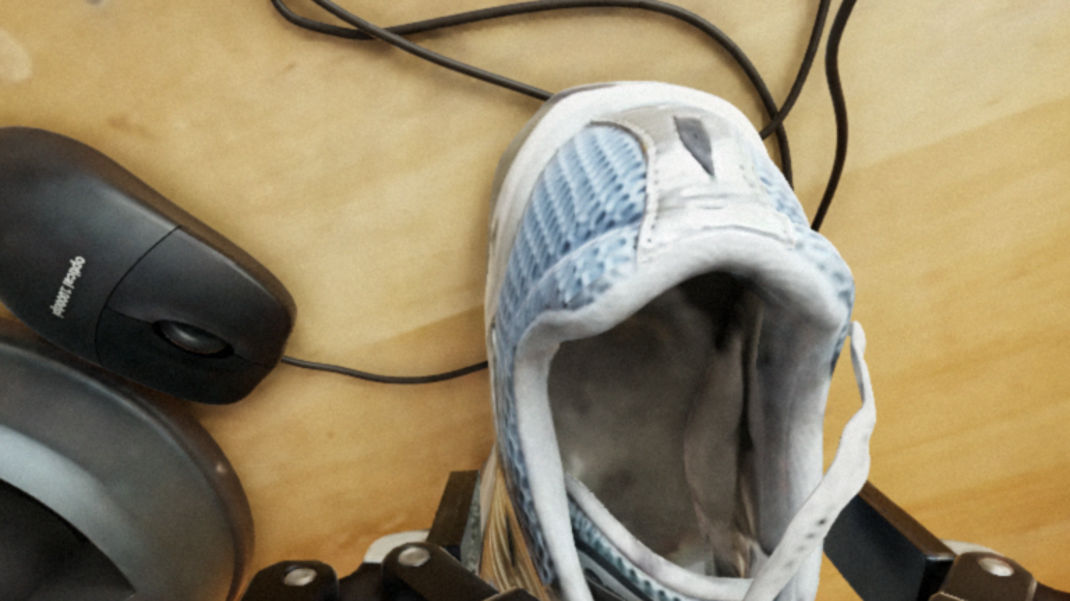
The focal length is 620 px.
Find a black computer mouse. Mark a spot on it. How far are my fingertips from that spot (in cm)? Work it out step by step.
Where the fingertips would meet: pixel (644, 485), depth ≈ 16.8 cm
Black computer mouse: pixel (38, 194), depth ≈ 17.3 cm
Ahead = object depth − fingertip depth = 17.3 − 16.8 = 0.5 cm
Right of the fingertips ≈ -16.7 cm
Down from the fingertips ≈ -8.0 cm
Distance = √(ahead² + right² + down²) = √(0.5² + (-16.7)² + (-8.0)²) = 18.5 cm
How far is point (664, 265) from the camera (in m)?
0.099
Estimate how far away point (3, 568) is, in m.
0.207
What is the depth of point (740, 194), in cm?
10.6
